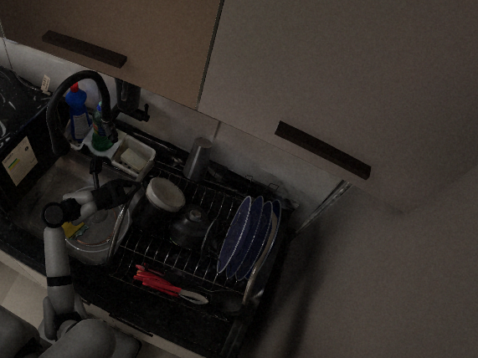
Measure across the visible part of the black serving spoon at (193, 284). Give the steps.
Physical size ≈ 26.4 cm
Opposite edges: (159, 267), (244, 310)
Apparent size = √((244 - 159)² + (310 - 267)²) = 95 px
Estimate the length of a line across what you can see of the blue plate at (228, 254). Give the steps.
Physical size ≈ 21.0 cm
Opposite edges: (221, 271), (251, 198)
Apparent size = √((251 - 221)² + (271 - 198)²) = 79 px
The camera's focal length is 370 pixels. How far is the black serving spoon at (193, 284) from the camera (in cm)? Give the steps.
Depth = focal length × physical size / apparent size = 370 × 26.4 / 95 = 102.8 cm
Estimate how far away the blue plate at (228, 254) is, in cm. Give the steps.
Depth = focal length × physical size / apparent size = 370 × 21.0 / 79 = 98.4 cm
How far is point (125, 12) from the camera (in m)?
0.435
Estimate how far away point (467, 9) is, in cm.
24.6
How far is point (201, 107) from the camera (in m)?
0.541
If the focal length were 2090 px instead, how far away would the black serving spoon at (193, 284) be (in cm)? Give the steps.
Depth = focal length × physical size / apparent size = 2090 × 26.4 / 95 = 580.8 cm
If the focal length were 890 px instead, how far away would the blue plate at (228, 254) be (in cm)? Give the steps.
Depth = focal length × physical size / apparent size = 890 × 21.0 / 79 = 236.6 cm
